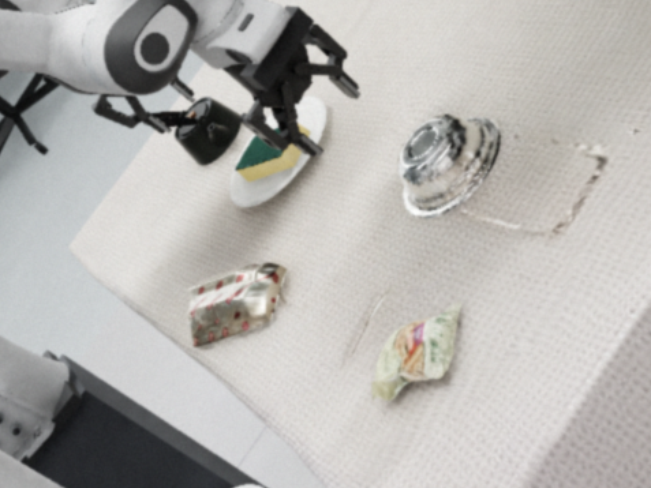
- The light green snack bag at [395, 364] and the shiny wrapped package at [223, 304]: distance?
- about 0.34 m
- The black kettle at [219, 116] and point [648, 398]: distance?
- about 0.90 m
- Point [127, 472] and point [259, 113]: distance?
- about 0.63 m
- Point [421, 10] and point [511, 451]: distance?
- about 0.74 m
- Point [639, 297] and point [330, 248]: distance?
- about 0.47 m
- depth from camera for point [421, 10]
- about 1.62 m
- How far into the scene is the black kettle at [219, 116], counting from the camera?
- about 1.80 m
